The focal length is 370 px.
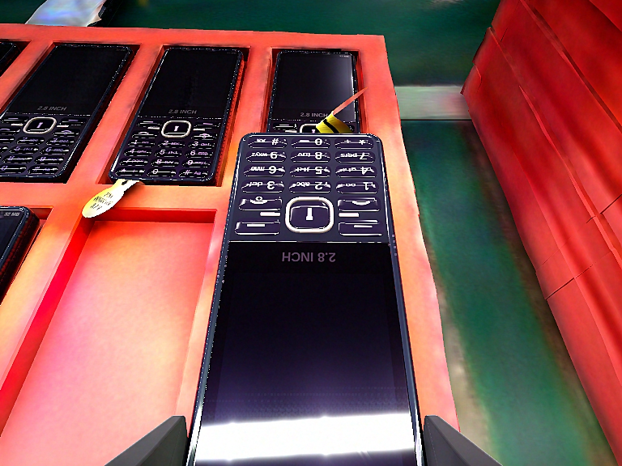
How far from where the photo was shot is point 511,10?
0.697 ft

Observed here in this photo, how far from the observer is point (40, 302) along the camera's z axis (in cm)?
14.8

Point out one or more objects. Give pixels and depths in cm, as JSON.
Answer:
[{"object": "phone", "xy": [337, 343], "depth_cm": 9.7}]

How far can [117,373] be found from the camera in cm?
14.3

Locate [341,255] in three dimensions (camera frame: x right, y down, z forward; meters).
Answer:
(0.009, 0.007, 0.112)

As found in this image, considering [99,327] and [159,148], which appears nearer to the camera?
[99,327]

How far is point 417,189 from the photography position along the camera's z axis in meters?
0.223

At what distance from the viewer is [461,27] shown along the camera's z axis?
0.344m

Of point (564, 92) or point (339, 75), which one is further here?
point (339, 75)

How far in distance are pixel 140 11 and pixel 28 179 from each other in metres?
0.243

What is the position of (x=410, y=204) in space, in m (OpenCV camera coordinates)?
(0.049, -0.014, 0.181)

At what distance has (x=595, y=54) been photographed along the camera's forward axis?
5.97 inches

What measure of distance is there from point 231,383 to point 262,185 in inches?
2.53

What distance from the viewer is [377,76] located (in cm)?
24.4

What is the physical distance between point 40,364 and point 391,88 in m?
0.232

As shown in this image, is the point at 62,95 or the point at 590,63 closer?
the point at 590,63

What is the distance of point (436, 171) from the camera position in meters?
0.233
